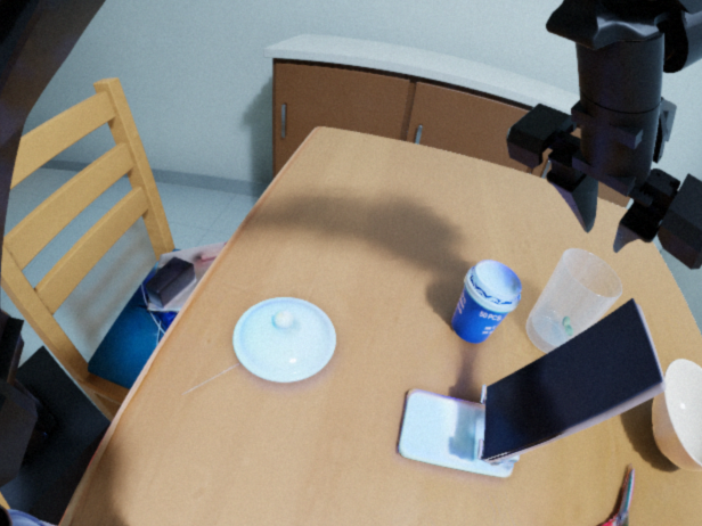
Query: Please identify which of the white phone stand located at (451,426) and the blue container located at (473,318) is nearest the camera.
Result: The white phone stand.
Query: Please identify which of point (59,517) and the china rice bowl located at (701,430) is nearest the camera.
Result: Point (59,517).
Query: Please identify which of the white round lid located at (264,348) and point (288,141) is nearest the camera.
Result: The white round lid located at (264,348).
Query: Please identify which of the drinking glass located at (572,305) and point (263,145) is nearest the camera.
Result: The drinking glass located at (572,305).
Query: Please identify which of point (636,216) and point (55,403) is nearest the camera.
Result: Point (636,216).
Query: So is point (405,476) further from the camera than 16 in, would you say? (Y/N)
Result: N
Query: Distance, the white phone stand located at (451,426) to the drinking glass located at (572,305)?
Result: Estimated: 6.7 in.
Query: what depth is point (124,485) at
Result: It's roughly 8.5 in from the lens.
